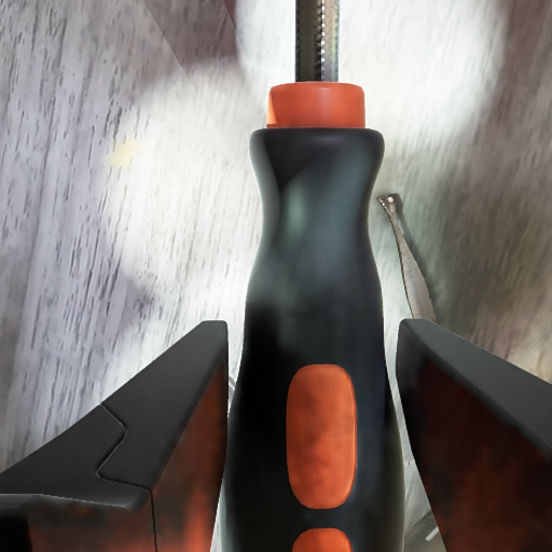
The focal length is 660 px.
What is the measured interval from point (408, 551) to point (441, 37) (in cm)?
18.1

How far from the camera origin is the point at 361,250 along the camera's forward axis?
0.10m

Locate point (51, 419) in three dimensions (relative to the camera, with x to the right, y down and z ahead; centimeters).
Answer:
(-7.9, 5.0, 23.2)

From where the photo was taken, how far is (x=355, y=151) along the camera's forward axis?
93mm

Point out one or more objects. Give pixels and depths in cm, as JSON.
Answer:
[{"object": "metal tweezers", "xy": [412, 290], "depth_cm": 21.6}]

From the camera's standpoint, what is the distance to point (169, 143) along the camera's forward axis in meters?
0.21

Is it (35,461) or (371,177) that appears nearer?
(35,461)

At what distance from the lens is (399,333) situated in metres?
0.11

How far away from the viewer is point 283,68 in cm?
20.4

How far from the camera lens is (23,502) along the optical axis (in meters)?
0.03

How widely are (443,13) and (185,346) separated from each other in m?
0.15

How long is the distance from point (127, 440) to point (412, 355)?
0.159 ft

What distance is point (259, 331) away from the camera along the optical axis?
0.328ft

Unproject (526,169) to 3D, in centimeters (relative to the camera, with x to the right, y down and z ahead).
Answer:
(8.1, -3.4, 21.4)

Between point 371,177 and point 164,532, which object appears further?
point 371,177

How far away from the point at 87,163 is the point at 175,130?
0.03 m

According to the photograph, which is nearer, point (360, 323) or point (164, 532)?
point (164, 532)

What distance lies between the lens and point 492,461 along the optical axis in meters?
0.07
